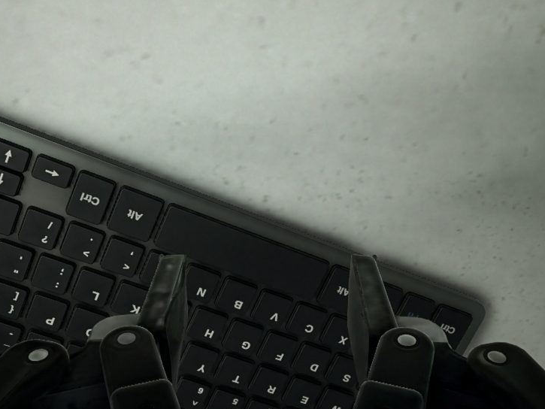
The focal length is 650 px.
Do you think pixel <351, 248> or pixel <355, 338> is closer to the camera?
pixel <355, 338>

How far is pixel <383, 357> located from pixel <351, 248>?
17.6 centimetres

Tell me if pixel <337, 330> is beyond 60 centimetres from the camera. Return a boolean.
false

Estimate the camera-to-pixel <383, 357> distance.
14.1 centimetres

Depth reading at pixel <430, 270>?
32.4 centimetres

